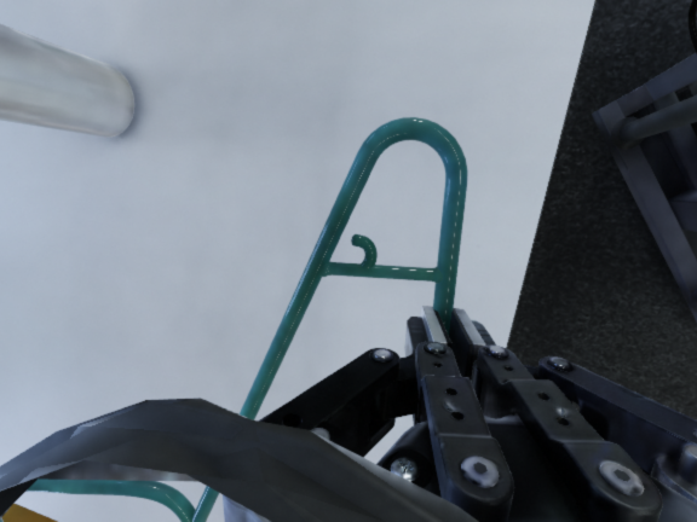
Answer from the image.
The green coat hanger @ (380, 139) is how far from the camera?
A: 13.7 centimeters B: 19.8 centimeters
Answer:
A
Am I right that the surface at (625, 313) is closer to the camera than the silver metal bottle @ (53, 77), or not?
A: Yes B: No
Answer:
B
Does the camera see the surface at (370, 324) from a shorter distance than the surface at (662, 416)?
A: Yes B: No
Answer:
B
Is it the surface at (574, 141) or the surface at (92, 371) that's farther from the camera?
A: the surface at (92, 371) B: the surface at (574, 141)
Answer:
B
